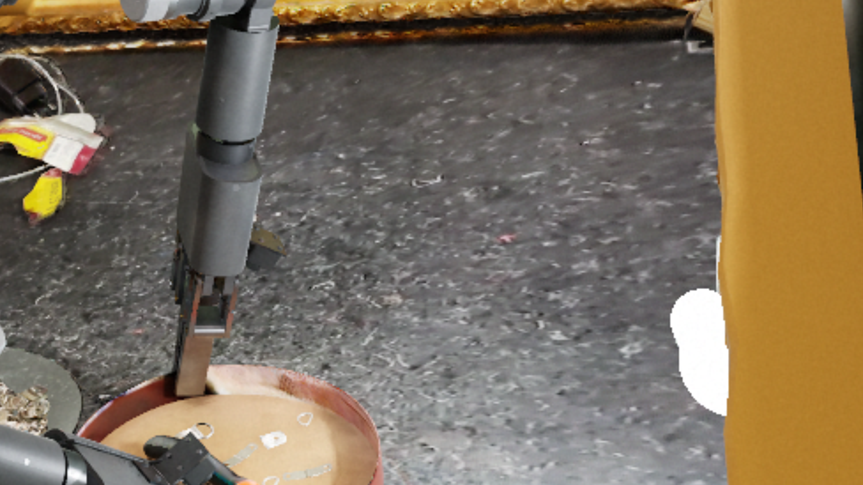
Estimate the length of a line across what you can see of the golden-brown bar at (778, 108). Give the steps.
Real size ≈ 4.2 cm
Edges: (716, 114), (852, 103)
Apparent size = √((852 − 716)² + (114 − 103)²) = 136 px
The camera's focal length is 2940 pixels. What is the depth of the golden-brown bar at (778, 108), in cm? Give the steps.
Distance = focal length × real size ÷ apparent size = 2940 × 4.2 ÷ 136 = 90.8 cm
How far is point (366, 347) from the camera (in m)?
2.276
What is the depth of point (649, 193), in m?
2.427
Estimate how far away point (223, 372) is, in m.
2.188
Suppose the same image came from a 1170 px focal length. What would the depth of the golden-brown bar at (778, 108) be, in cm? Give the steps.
Distance = focal length × real size ÷ apparent size = 1170 × 4.2 ÷ 136 = 36.1 cm
